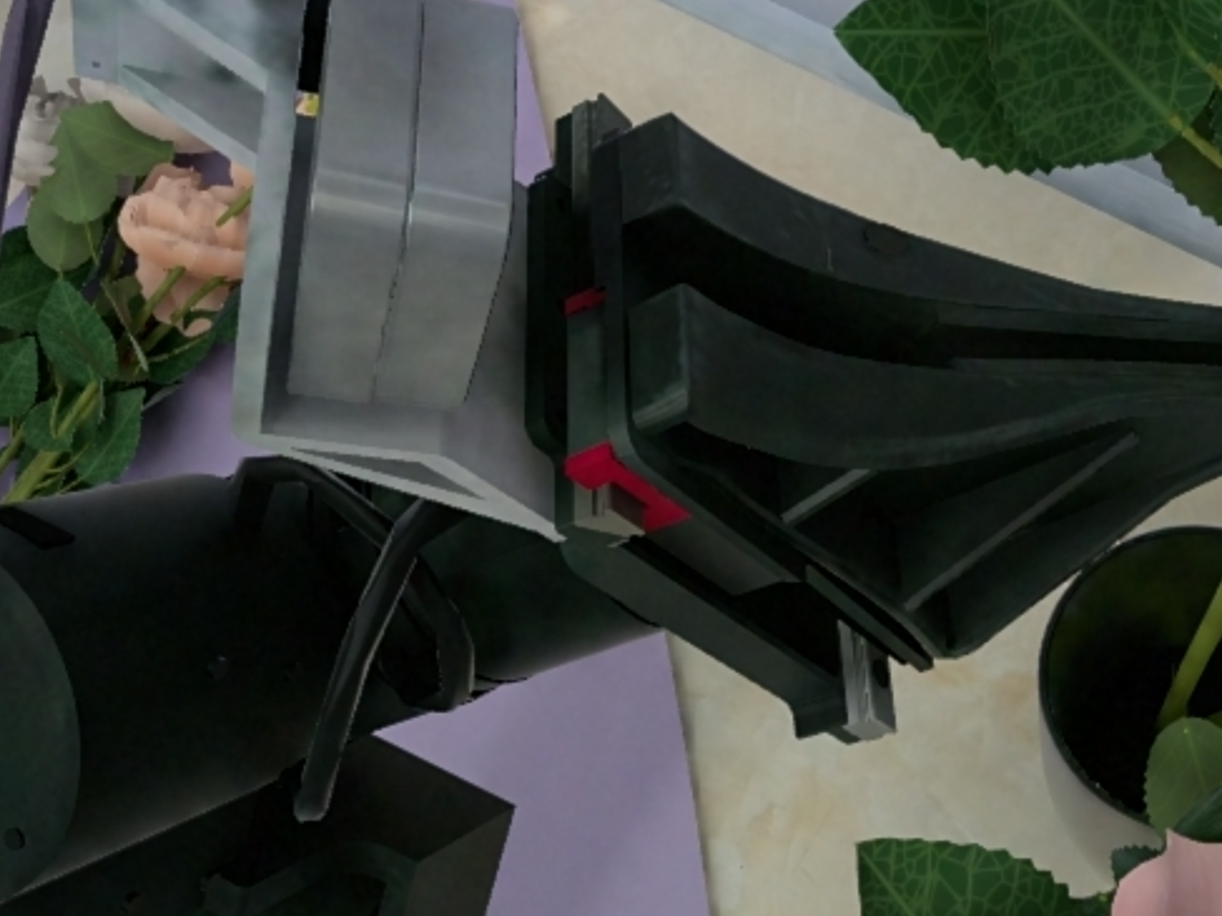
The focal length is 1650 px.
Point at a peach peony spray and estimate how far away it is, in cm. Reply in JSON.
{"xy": [186, 257], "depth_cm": 67.8}
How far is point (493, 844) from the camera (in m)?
0.335
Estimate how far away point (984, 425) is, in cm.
25.9
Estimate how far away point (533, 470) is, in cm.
23.8
